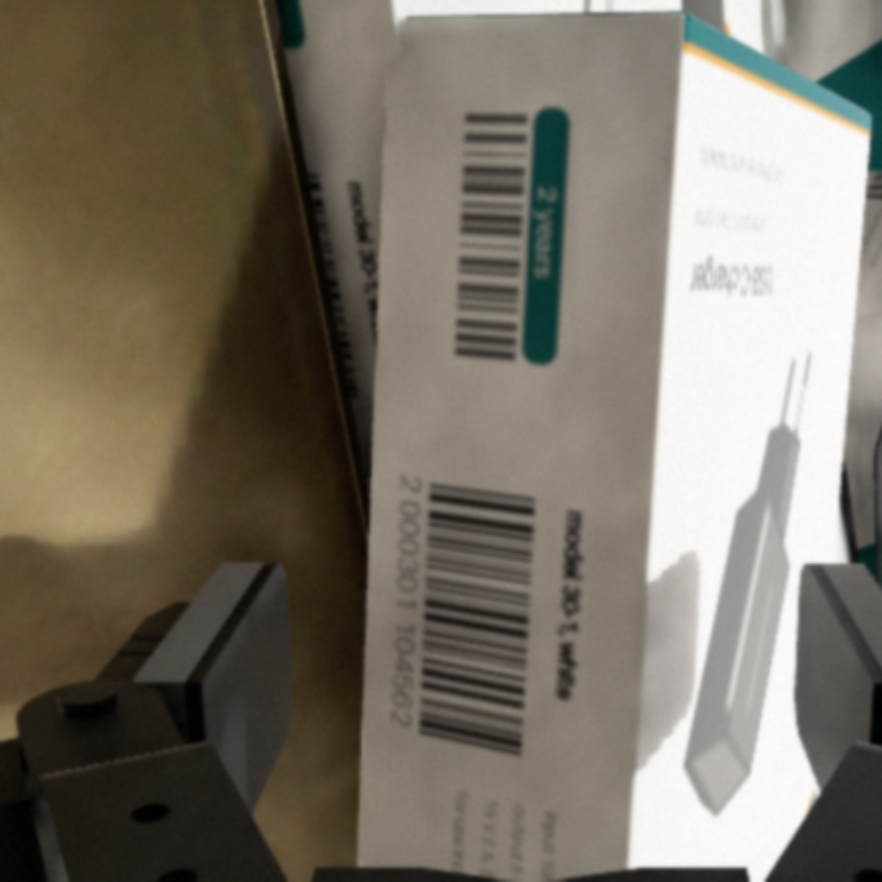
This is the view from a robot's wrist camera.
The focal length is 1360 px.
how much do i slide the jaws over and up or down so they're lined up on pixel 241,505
left 0.041 m, up 0.010 m
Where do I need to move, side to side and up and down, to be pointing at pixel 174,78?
left 0.043 m, up 0.066 m
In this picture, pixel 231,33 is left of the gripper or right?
left
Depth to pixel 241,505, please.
0.183 m
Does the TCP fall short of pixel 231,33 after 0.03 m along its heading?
no
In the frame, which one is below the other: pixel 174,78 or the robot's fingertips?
the robot's fingertips
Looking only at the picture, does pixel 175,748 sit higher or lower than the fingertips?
lower
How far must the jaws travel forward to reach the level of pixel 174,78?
0.012 m
